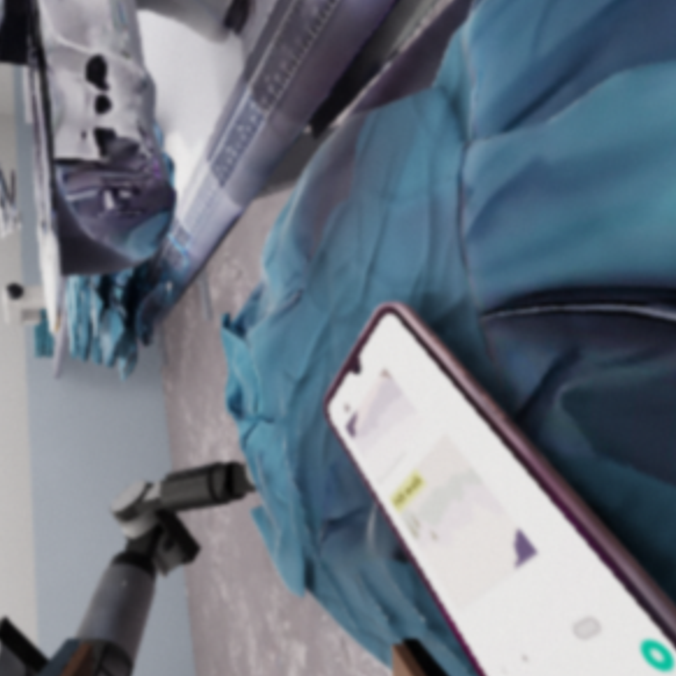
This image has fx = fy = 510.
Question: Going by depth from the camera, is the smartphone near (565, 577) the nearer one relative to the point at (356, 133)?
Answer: Yes.

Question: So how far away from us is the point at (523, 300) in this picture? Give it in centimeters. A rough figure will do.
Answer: 19 centimeters.

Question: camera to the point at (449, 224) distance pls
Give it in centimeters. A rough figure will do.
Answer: 22 centimeters.

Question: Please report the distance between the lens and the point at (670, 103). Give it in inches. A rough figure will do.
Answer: 6 inches.

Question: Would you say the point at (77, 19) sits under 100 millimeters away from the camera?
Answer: No.

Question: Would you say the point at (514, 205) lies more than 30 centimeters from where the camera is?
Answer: No.

